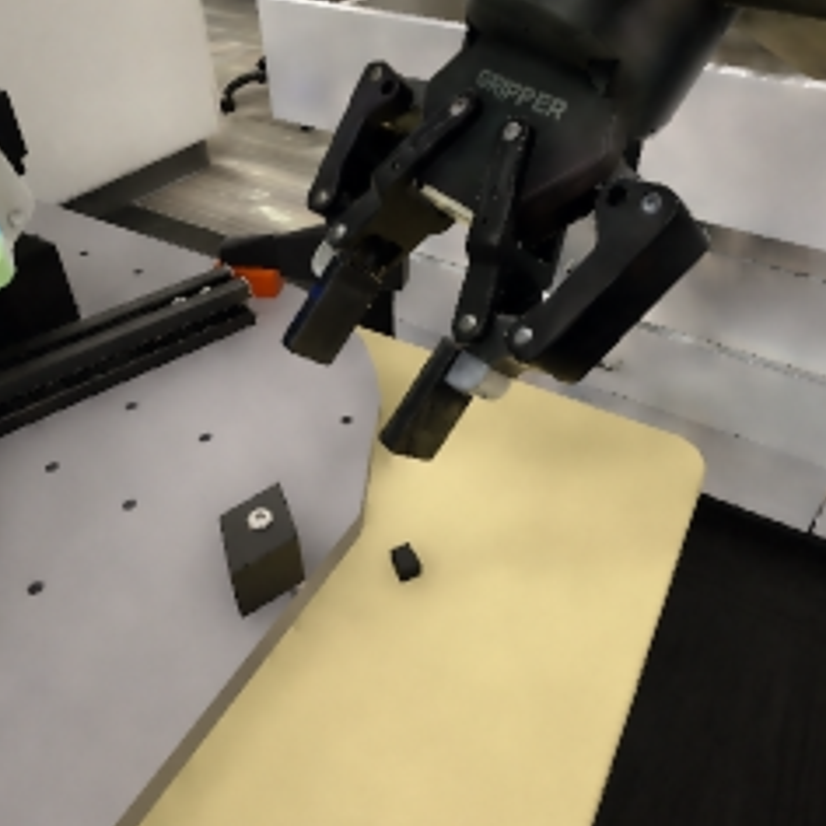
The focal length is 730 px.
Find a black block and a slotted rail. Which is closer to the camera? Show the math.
Black block: at (253, 582), depth ≈ 23.8 cm
Slotted rail: at (187, 327), depth ≈ 35.6 cm
Depths: 23.8 < 35.6
Closer: black block
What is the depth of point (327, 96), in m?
0.84
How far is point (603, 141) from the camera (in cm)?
20.1
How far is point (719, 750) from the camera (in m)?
0.98
